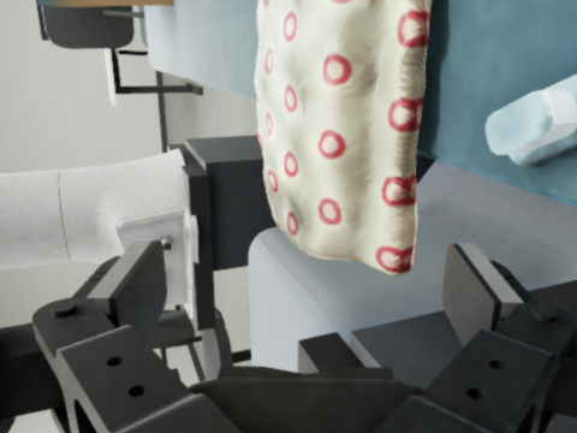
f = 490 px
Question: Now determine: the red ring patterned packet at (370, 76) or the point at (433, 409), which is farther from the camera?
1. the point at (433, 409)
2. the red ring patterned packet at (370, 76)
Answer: 2

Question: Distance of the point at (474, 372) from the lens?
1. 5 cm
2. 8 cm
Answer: 2

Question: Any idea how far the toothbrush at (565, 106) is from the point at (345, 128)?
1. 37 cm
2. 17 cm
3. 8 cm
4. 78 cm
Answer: 3

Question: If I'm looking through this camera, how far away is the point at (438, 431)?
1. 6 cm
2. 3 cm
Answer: 1

